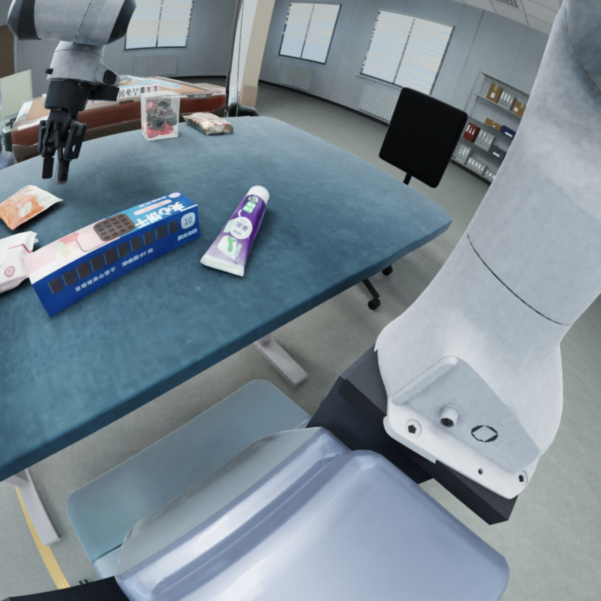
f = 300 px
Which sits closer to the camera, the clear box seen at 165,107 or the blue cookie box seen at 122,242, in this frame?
It looks like the blue cookie box is nearer.
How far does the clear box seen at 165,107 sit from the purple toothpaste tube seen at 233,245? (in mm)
Best guess: 496 millimeters.
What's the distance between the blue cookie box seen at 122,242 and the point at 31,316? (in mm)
Close to 132 millimeters.
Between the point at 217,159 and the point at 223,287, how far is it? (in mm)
371 millimeters
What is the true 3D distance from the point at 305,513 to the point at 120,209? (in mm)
Roughly 442 millimeters in a straight line.
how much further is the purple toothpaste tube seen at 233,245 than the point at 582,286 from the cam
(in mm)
My estimate is 228 millimeters.
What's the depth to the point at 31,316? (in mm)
It's about 231 millimeters away.
